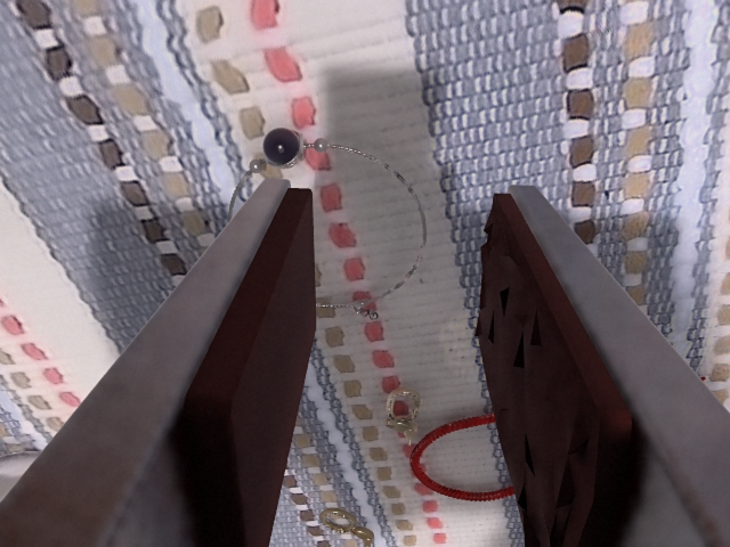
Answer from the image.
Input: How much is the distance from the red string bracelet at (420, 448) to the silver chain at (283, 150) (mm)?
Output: 132 millimetres
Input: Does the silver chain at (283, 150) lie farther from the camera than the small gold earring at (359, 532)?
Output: no
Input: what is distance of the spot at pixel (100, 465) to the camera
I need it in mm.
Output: 31 millimetres
